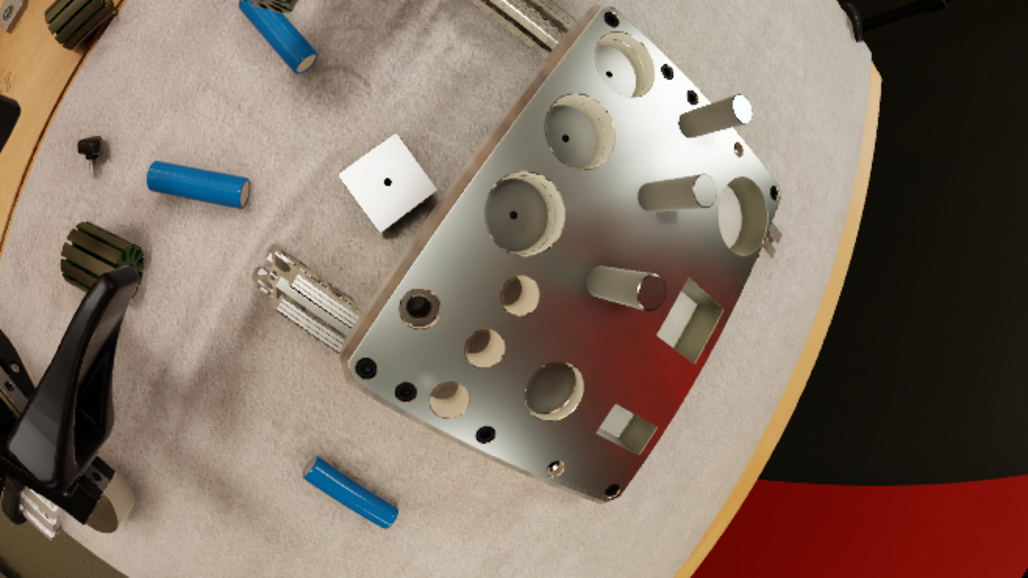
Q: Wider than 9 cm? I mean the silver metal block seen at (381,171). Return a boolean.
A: false
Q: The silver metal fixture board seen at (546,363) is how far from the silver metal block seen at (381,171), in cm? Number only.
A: 12.8
